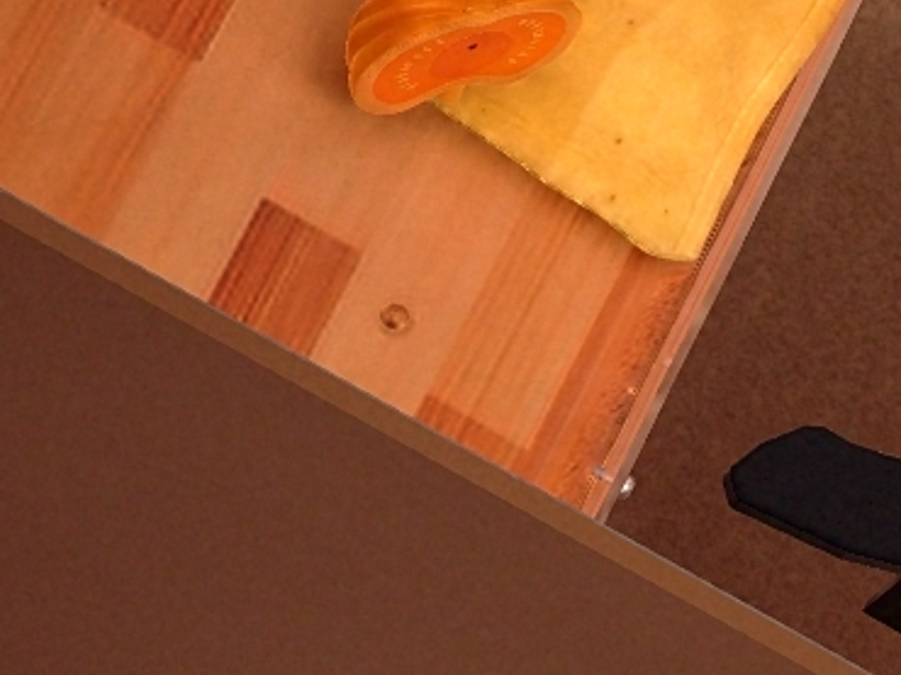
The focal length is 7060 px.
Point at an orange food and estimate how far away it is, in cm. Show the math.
Location: (395, 62)
Endpoints: (345, 50), (572, 1)
Size in the image = sqrt((572 - 345)^2 + (50 - 1)^2) = 232 px
Physical size ≈ 5.8 cm
Depth = focal length * physical size / size in the image = 7060 * 5.8 / 232 = 176.5 cm
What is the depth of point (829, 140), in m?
2.401
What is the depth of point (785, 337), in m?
2.378
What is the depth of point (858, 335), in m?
2.386
